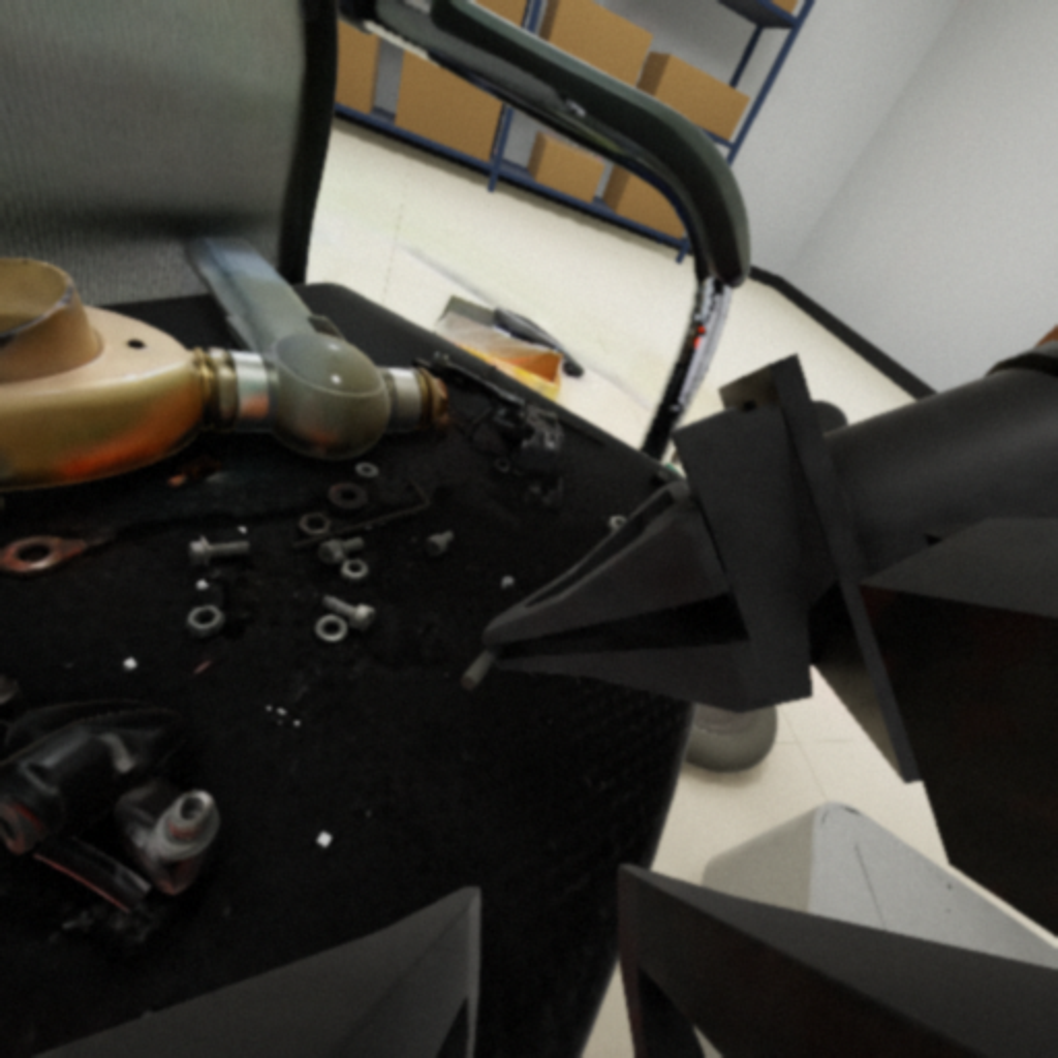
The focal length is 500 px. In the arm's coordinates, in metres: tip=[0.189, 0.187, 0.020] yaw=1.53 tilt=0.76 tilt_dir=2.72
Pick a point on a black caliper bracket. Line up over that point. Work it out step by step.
Black caliper bracket: pixel (153, 817)
Spot straight below the gripper: (429, 983)
Error right in the image: about -0.080 m
Error up in the image: about 0.027 m
Image right, in the arm's axes = (cos(yaw), sin(yaw)) = (cos(1.53), sin(1.53)) = (0.041, 0.999)
Image up, in the arm's axes = (-sin(yaw), cos(yaw)) = (-0.999, 0.041)
Move = error right * image right + error up * image up = -0.080 * (0.041, 0.999) + 0.027 * (-0.999, 0.041) = (-0.030, -0.079) m
New position = tip + move = (0.189, 0.187) + (-0.030, -0.079) = (0.159, 0.108) m
Distance to move = sqrt((-0.030)^2 + (-0.079)^2) = 0.085 m
Lined up before moving (within 0.02 m)? 0.085 >= 0.02, so no
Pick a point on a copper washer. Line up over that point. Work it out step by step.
Copper washer: pixel (52, 561)
Spot straight below the gripper: (429, 983)
Error right in the image: about -0.158 m
Error up in the image: about 0.111 m
Image right, in the arm's axes = (cos(yaw), sin(yaw)) = (cos(1.53), sin(1.53)) = (0.041, 0.999)
Image up, in the arm's axes = (-sin(yaw), cos(yaw)) = (-0.999, 0.041)
Move = error right * image right + error up * image up = -0.158 * (0.041, 0.999) + 0.111 * (-0.999, 0.041) = (-0.117, -0.153) m
New position = tip + move = (0.189, 0.187) + (-0.117, -0.153) = (0.072, 0.034) m
Distance to move = sqrt((-0.117)^2 + (-0.153)^2) = 0.193 m
Lined up before moving (within 0.02 m)? 0.193 >= 0.02, so no
